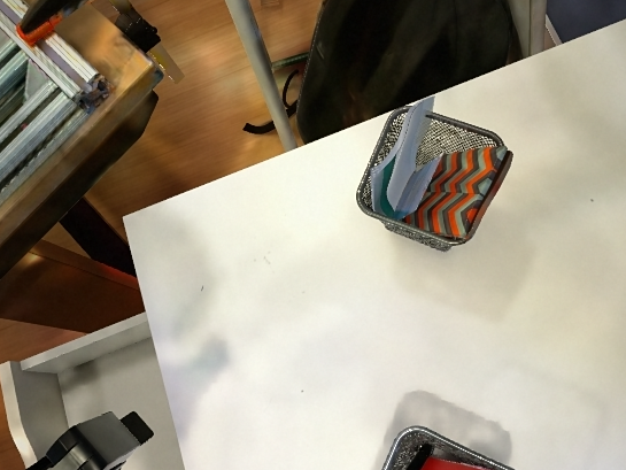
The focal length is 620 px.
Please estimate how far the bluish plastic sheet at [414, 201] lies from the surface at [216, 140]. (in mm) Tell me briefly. Just about 1050 mm.
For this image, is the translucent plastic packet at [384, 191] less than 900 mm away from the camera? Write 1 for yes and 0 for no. 1
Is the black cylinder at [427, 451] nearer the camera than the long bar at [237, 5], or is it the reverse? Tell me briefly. The black cylinder is nearer.
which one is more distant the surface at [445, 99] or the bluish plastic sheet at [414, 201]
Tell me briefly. The surface at [445, 99] is the farther one.
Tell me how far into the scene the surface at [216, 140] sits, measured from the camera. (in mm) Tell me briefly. Its depth is about 1487 mm.
